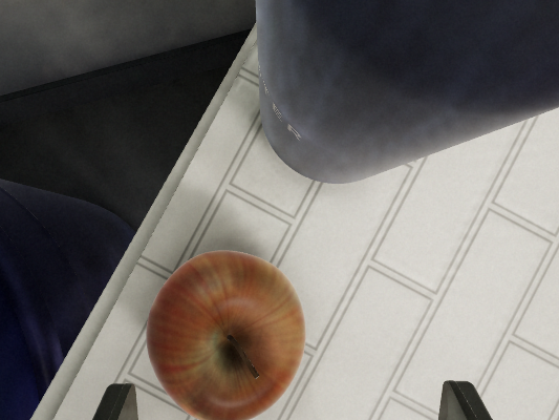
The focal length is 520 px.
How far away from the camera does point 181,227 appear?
0.239 metres

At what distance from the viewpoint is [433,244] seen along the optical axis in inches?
9.54

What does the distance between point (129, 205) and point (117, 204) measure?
0.025 m

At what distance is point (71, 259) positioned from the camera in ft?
1.944

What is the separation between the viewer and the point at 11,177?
110.5 cm

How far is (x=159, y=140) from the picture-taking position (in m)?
1.115

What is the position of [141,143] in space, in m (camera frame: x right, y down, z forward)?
(-0.300, -0.144, 1.114)

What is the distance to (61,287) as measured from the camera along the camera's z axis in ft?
1.657

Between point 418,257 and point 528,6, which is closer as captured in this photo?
point 528,6

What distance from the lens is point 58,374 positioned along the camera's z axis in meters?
0.240

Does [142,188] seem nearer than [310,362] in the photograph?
No

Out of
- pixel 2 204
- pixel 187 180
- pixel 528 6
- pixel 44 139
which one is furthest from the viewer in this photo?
pixel 44 139

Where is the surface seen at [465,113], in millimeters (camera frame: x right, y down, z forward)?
(28, -14, 78)

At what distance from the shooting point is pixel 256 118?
0.240 m

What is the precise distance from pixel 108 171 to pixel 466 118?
1.107 m

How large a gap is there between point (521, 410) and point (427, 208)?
4.09 inches

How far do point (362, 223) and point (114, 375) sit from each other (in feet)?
0.441
